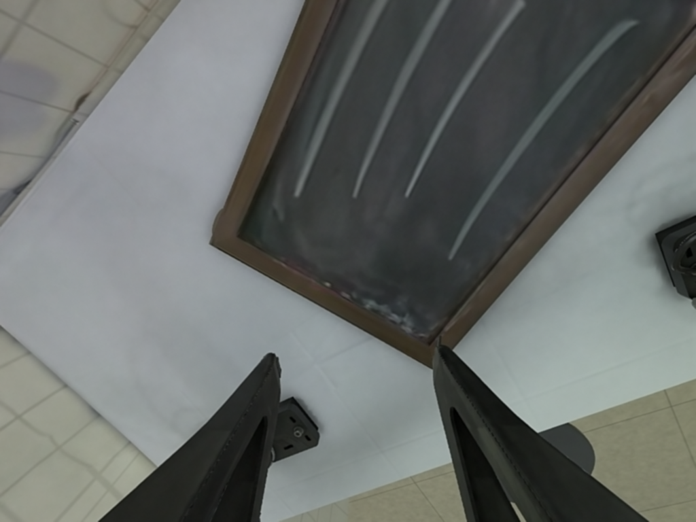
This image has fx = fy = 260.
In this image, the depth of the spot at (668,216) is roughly 10 inches.
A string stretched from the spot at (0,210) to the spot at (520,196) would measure 24 inches.
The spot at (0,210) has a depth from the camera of 13 inches.
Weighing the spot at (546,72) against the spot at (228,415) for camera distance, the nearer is the spot at (228,415).
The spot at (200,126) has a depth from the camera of 11 inches.
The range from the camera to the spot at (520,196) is 10 inches.
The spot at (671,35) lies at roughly 8 inches from the camera.
